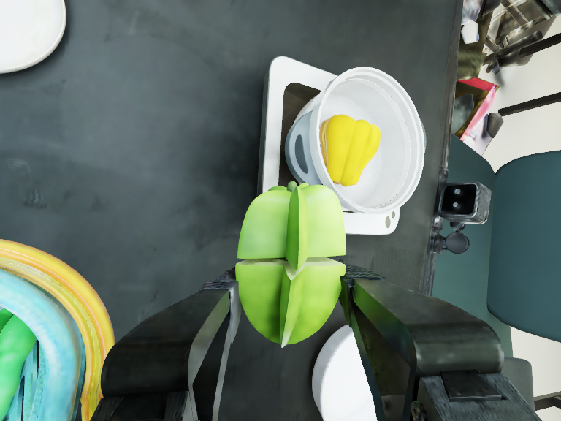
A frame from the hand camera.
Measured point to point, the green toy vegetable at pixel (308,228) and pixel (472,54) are one hundred three centimetres apart.
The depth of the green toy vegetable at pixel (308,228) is twelve centimetres.
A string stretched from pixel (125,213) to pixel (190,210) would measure five centimetres.
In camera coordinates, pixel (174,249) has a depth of twenty-five centimetres.
